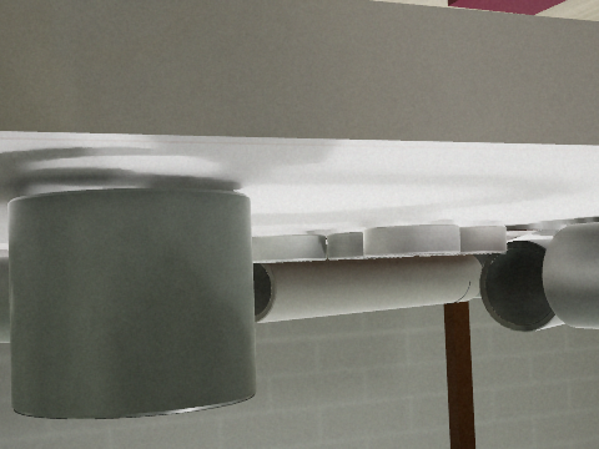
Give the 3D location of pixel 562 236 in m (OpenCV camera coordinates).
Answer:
(0.064, 0.003, 0.214)

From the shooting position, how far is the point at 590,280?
0.658 ft

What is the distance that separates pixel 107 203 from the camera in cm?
8.5

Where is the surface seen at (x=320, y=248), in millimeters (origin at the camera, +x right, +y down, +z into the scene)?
(5, 6, 207)

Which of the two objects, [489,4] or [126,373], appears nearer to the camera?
[126,373]

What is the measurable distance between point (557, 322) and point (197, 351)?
0.598 feet

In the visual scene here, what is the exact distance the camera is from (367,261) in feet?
1.010

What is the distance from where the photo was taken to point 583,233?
0.684 feet

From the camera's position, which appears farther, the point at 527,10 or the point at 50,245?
the point at 527,10

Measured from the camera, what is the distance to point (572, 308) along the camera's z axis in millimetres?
209

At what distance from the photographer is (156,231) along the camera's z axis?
86 millimetres

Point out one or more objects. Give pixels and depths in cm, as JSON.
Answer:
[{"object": "short grey pipe", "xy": [119, 319], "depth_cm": 8.4}]

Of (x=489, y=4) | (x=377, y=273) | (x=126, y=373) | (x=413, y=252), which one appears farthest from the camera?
(x=489, y=4)

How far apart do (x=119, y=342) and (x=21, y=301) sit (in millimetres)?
12

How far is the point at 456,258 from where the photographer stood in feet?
1.178

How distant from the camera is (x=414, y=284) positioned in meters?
0.327
